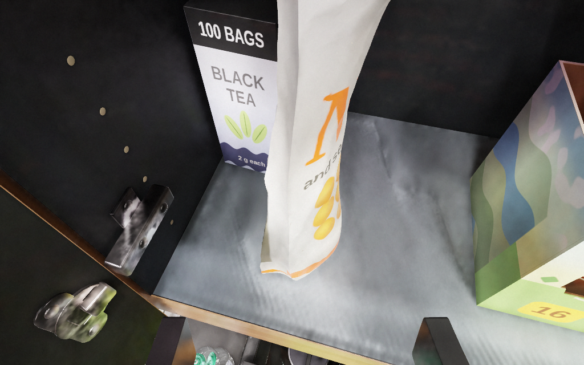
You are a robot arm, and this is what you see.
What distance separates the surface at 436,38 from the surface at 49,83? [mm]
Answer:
310 millimeters
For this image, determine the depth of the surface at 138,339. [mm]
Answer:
273 millimeters
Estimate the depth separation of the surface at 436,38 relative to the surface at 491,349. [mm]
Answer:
57 millimeters
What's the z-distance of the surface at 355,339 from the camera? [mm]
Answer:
260 millimeters
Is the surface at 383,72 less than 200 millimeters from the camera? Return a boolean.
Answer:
false
